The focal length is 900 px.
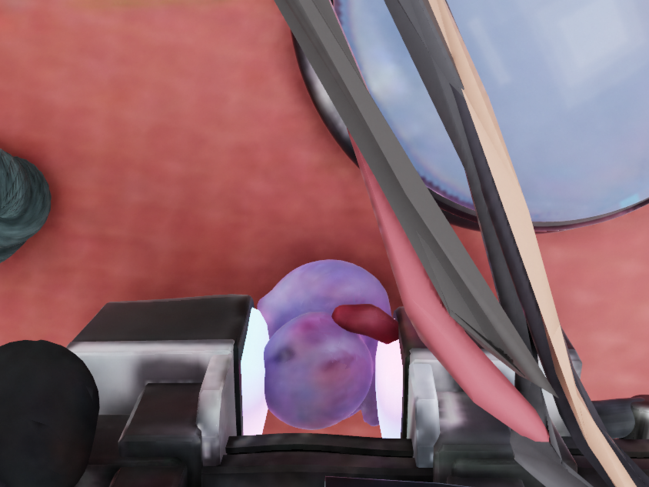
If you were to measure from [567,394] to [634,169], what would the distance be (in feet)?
0.281

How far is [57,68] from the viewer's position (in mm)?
176

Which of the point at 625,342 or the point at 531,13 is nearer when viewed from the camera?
the point at 531,13

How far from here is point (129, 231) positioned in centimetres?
18.6

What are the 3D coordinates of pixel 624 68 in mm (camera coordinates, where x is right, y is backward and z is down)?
(46, -137, -27)

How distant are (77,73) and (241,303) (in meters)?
0.059

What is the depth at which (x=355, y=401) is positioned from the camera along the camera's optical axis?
15.2cm

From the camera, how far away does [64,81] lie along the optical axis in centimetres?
17.7

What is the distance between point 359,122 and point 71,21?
13.1cm

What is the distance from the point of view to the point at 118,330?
0.475 feet

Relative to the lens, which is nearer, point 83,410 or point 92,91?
point 83,410

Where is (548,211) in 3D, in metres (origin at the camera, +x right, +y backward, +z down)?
(0.037, -0.151, -0.005)

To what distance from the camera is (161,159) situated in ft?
0.596

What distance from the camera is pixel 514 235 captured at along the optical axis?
0.065 m

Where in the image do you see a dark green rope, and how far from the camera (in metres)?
(18, 203), 0.172 metres

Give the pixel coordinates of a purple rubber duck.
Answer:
(322, 342)

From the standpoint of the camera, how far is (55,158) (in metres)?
0.182

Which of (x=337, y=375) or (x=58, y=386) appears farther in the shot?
(x=337, y=375)

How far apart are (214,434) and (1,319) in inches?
3.44
